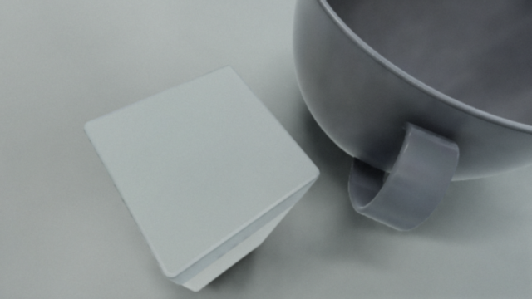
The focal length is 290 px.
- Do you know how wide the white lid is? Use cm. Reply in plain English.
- 5.6 centimetres wide.
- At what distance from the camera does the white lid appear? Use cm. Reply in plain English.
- Its depth is about 8.8 centimetres.
